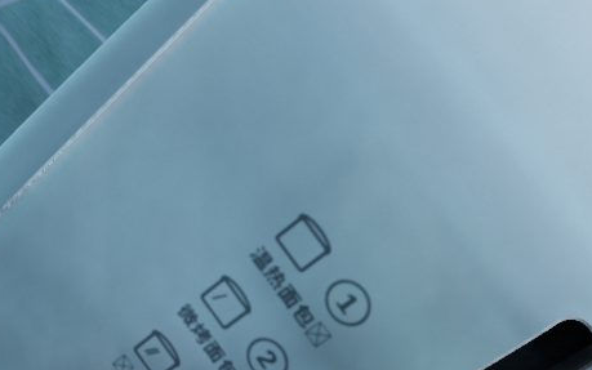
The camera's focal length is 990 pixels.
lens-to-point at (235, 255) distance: 11.4 cm
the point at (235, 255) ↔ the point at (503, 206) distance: 3.2 cm
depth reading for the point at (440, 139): 10.1 cm
